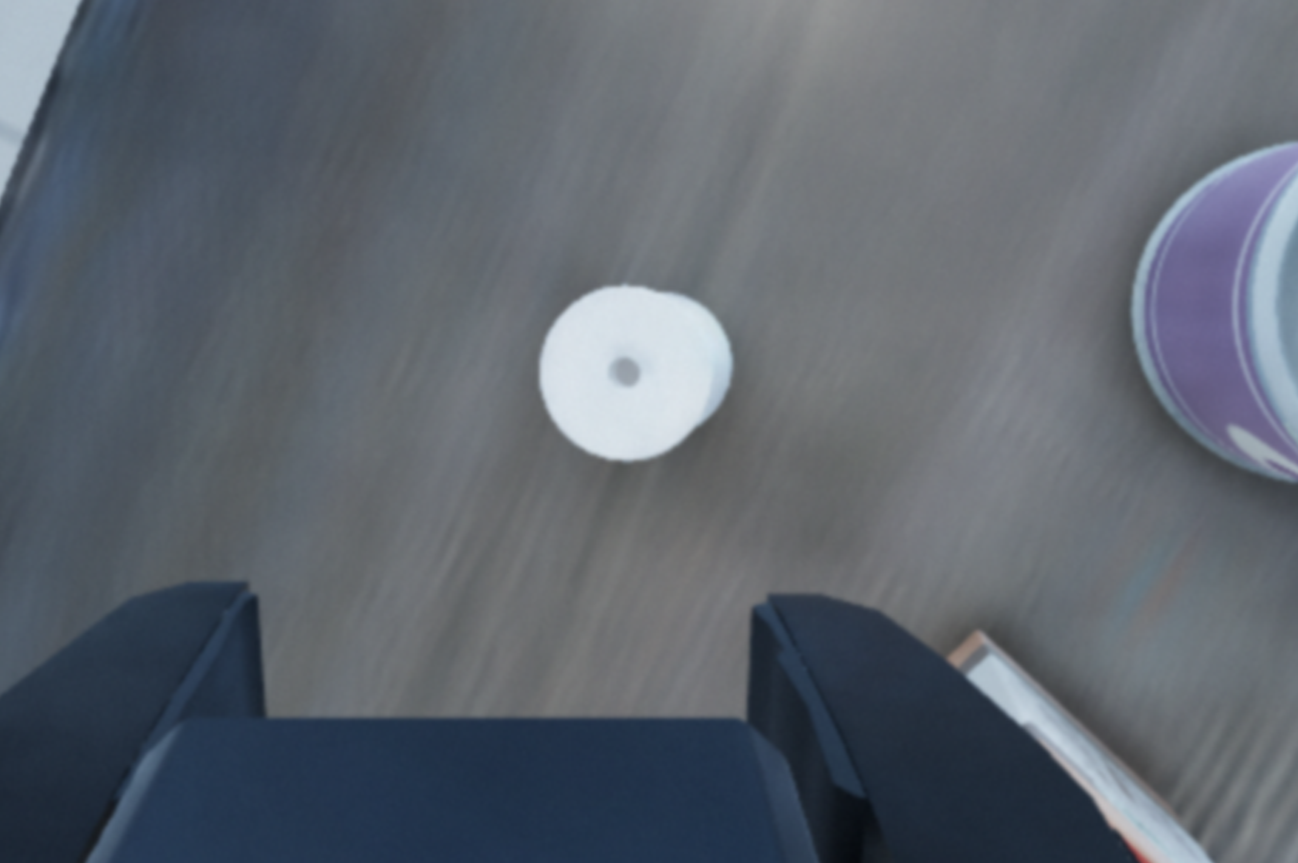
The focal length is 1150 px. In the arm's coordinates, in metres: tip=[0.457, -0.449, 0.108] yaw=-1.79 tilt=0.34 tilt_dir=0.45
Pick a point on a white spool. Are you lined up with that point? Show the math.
White spool: pixel (651, 367)
Spot straight below the gripper: (655, 500)
Offset right in the image: about 0.006 m
Offset up in the image: about 0.030 m
Image right, in the arm's axes = (cos(yaw), sin(yaw)) = (cos(-1.79), sin(-1.79)) = (-0.217, -0.976)
Image up, in the arm's axes = (-sin(yaw), cos(yaw)) = (0.976, -0.217)
Move = offset right * image right + offset up * image up = 0.006 * (-0.217, -0.976) + 0.030 * (0.976, -0.217) = (0.028, -0.012) m
Goal = tip + move = (0.457, -0.449) + (0.028, -0.012) = (0.485, -0.461) m
Distance to move = sqrt(0.028^2 + (-0.012)^2) = 0.030 m
Lined up (within 0.02 m)? 0.030 >= 0.02, so no
